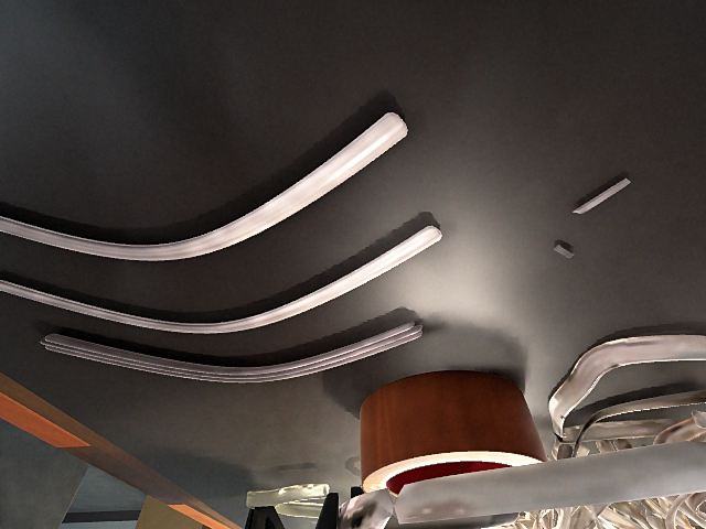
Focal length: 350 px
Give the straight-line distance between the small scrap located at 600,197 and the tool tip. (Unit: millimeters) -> Approximately 125 mm.
